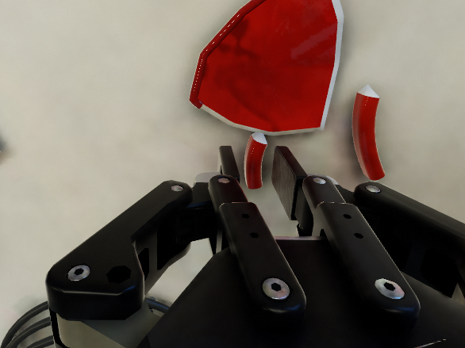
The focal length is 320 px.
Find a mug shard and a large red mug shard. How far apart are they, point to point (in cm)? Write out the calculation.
Mug shard: at (258, 147), depth ≈ 17.4 cm
Large red mug shard: at (290, 58), depth ≈ 16.7 cm
Gap in the image plane ≈ 5.0 cm
Depth gap = 17.4 − 16.7 = 0.7 cm
Straight-line distance = √(gap in the image plane² + depth gap²) = √(5.0² + 0.7²) = 5.0 cm
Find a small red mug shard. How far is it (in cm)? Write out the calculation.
Position in the image: (373, 170)
Edge pixels: (364, 87), (370, 179)
Size in the image = √((370 − 364)² + (179 − 87)²) = 92 px
Actual size ≈ 5.4 cm
Distance = focal length × actual size ÷ size in the image = 320 × 5.4 ÷ 92 = 18.8 cm
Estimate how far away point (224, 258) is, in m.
0.087
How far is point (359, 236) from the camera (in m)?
0.088
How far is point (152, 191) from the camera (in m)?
0.115
